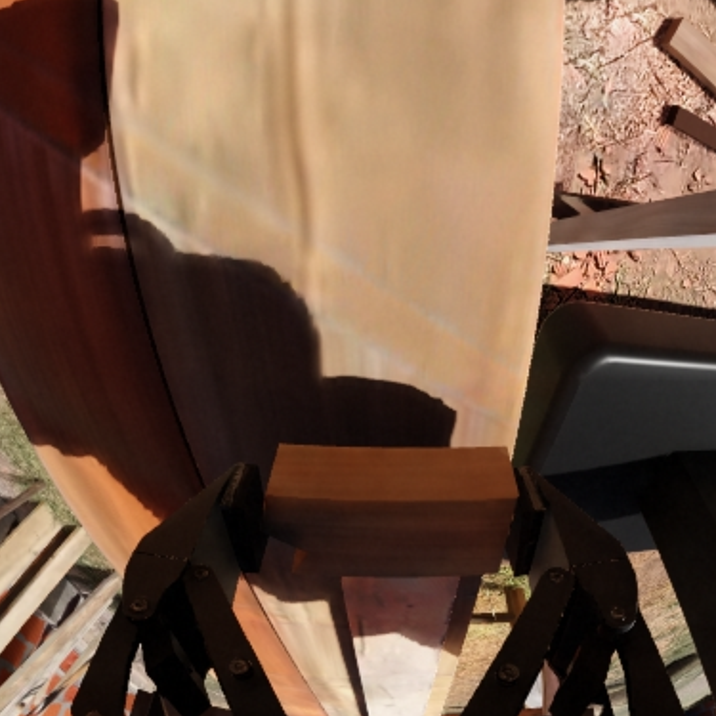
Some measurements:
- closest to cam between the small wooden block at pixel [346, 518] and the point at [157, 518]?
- The small wooden block at pixel [346, 518], by the look of it.
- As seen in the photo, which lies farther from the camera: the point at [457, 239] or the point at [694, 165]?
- The point at [694, 165] is the more distant one.
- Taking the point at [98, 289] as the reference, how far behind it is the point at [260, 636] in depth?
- It's 5.7 in farther away.
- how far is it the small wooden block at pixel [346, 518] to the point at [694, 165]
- Around 36.3 in.
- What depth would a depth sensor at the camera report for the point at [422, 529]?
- The camera is 4.7 in from the point at [422, 529].
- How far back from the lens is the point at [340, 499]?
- It's about 4.5 in away.
